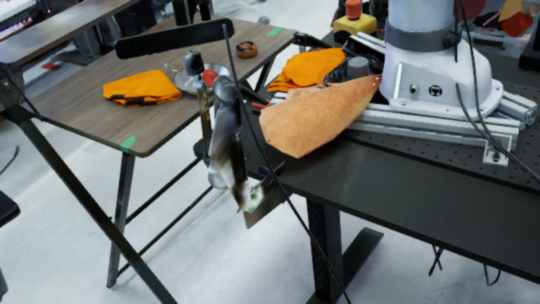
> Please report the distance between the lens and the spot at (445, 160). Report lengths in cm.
98 cm
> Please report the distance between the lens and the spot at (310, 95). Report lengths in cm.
108 cm
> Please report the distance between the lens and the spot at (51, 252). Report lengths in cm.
198 cm
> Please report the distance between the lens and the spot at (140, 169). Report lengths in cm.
234 cm
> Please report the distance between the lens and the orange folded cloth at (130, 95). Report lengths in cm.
135 cm
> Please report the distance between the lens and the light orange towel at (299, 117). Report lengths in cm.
103 cm
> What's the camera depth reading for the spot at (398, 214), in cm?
90 cm
